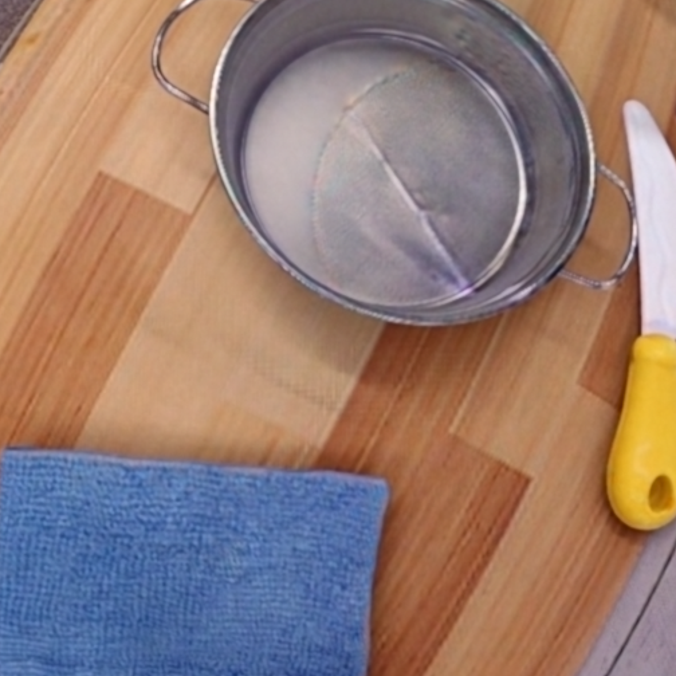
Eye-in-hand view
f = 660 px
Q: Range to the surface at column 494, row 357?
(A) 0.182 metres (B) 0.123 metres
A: (A)
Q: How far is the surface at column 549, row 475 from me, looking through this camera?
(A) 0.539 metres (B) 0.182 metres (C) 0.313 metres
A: (B)
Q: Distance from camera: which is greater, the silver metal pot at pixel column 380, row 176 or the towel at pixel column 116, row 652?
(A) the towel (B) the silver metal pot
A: (B)
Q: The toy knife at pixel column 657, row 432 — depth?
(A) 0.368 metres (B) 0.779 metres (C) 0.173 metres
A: (C)
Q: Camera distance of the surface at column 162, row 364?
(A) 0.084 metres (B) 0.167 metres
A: (B)
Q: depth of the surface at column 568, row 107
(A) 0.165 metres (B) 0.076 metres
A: (A)
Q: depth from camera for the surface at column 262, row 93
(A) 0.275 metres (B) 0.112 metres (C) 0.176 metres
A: (C)
